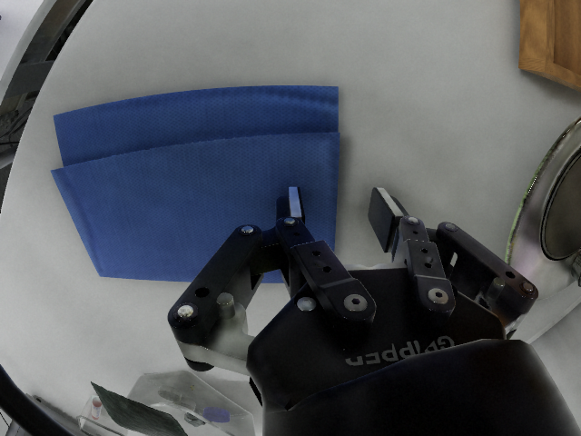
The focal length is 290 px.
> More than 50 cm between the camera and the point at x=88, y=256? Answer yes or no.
No.
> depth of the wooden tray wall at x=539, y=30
9.7 cm.
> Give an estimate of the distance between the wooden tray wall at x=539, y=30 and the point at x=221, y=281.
21.4 cm.
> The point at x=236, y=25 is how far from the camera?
12.8 cm.
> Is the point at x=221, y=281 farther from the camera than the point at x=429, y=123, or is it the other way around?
The point at x=429, y=123.
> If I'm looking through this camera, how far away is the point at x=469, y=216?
18.6 cm.
